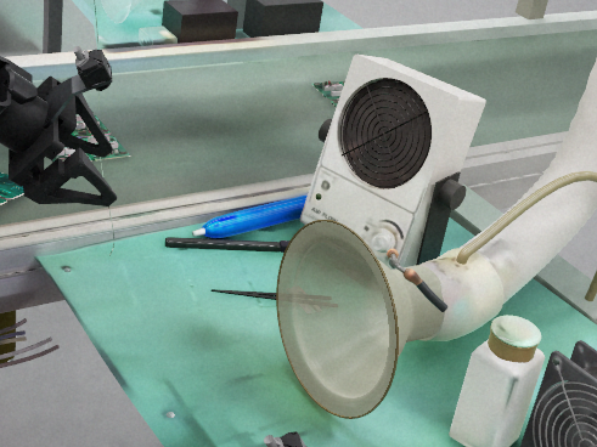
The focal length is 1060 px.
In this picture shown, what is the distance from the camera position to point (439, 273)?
1022mm

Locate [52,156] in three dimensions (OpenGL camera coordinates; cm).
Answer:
(-22.6, 6.2, -97.0)

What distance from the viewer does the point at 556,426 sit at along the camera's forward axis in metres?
0.980

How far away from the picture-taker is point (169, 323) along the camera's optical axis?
3.585 ft

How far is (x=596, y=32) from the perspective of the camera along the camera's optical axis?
213.5cm

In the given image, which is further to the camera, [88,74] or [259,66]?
[259,66]

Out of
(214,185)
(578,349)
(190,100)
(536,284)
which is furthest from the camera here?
(190,100)

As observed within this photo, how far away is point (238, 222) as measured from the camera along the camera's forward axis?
1244 mm

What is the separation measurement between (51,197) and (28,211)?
0.263 m

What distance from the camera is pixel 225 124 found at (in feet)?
5.005

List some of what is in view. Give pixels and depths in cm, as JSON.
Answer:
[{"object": "white bottle", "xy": [480, 418], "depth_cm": 96.9}, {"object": "dark grey fan", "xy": [584, 402], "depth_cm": 94.3}, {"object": "fume extractor funnel", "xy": [351, 296], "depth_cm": 104.5}]

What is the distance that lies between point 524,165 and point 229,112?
0.437 meters

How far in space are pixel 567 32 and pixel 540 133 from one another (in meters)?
0.531

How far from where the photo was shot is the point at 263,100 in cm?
161.8

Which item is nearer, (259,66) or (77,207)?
(77,207)

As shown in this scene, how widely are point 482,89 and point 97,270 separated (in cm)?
86.5

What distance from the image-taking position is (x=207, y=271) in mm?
1186

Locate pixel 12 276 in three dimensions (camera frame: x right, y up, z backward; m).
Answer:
(-0.313, -0.058, -1.154)
